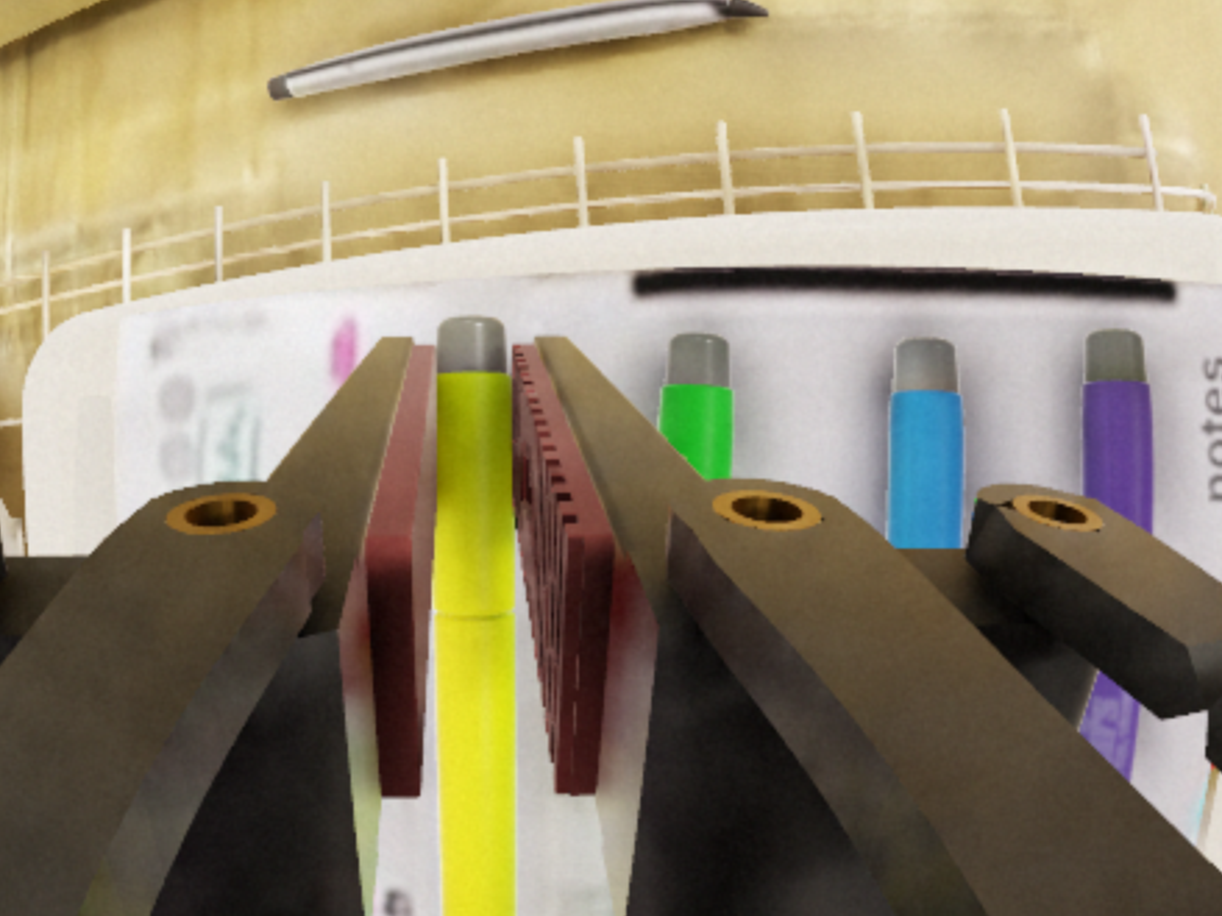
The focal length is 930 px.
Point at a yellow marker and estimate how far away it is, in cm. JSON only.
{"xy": [460, 644], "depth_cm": 12.5}
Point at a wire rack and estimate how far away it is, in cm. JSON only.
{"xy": [45, 316], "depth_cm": 26.9}
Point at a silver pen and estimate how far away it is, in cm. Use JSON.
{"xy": [686, 12], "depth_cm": 20.8}
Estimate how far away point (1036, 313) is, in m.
0.123
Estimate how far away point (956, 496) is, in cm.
12.2
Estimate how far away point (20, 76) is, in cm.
29.4
